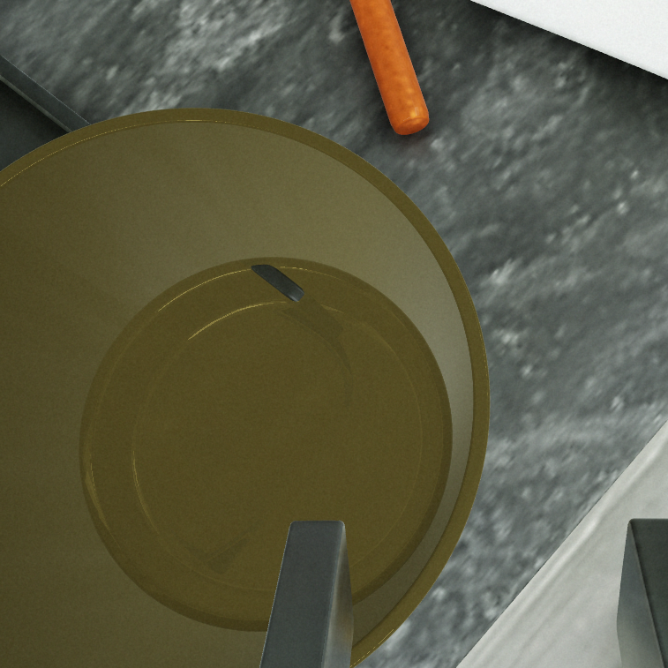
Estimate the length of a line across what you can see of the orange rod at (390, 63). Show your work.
Physical size ≈ 1.2 cm
Edge pixels: (372, 69), (409, 57)
Apparent size = √((409 - 372)² + (69 - 57)²) = 39 px
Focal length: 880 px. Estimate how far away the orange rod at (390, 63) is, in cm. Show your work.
Distance = focal length · physical size / apparent size = 880 · 1.2 / 39 = 27.1 cm
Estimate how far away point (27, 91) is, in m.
0.243
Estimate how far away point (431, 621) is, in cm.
24.3
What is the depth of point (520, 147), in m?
0.270
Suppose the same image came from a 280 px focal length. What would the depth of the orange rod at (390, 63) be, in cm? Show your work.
Distance = focal length · physical size / apparent size = 280 · 1.2 / 39 = 8.6 cm
